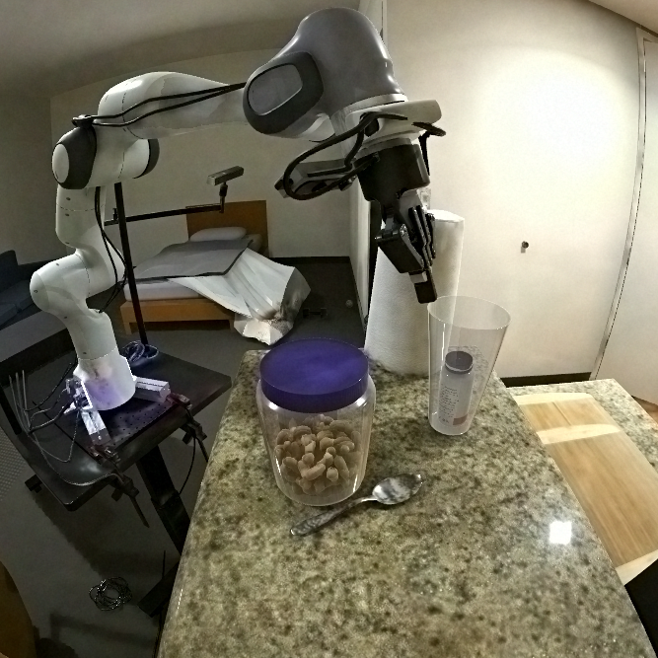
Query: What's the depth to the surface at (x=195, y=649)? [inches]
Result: 9.5 in.
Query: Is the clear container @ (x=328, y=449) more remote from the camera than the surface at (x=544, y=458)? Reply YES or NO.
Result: NO.
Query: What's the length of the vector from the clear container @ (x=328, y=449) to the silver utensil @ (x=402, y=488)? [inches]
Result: 5.5 in.
